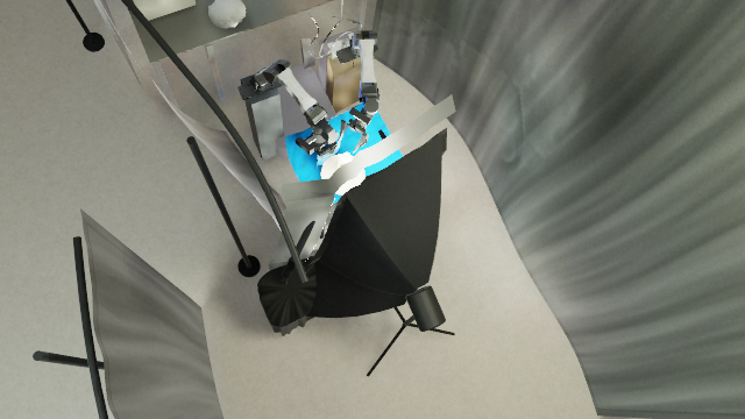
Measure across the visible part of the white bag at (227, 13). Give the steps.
Physical size ~ 17.6 cm
Endpoints: (208, 13), (245, 13)
Size in pixels = 245 - 208 = 37 px
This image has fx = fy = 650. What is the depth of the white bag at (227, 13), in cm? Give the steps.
Distance = focal length * physical size / size in pixels = 650 * 17.6 / 37 = 309.2 cm
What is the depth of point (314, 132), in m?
2.709
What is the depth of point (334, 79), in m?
3.402
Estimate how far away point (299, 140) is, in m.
2.722
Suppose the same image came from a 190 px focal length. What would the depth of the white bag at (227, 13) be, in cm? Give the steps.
Distance = focal length * physical size / size in pixels = 190 * 17.6 / 37 = 90.4 cm
